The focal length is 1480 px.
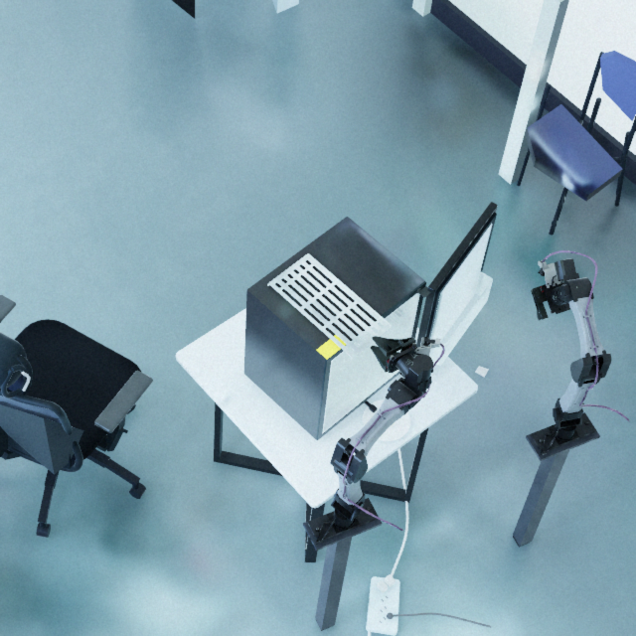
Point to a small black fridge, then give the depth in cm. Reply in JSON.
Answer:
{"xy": [333, 387], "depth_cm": 479.7}

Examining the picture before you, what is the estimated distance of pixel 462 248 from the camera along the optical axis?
15.074 feet

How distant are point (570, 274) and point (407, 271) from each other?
498mm

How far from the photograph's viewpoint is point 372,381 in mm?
4821

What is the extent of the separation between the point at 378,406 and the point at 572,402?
63.6cm

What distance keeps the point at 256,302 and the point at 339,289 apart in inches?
9.98

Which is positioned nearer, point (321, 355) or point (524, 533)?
point (321, 355)

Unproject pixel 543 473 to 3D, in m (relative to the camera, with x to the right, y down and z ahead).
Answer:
(0.759, 0.525, 4.978)

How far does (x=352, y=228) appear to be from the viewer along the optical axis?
4618mm

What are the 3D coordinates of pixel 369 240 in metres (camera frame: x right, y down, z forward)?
(0.159, -0.240, 4.593)

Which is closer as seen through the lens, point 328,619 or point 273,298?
point 273,298

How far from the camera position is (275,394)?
186.72 inches

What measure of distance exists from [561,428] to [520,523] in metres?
0.682

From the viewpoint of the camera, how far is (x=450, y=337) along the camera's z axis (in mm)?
4924

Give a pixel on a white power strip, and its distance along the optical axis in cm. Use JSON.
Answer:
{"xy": [387, 603], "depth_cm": 520.8}

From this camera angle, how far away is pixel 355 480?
4229mm

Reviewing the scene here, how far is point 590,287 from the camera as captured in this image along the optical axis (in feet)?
14.620

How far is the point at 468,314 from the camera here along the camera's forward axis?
15.856ft

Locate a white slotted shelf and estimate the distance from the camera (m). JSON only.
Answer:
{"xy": [291, 271], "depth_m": 4.494}

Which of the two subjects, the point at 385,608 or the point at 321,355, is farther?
the point at 385,608
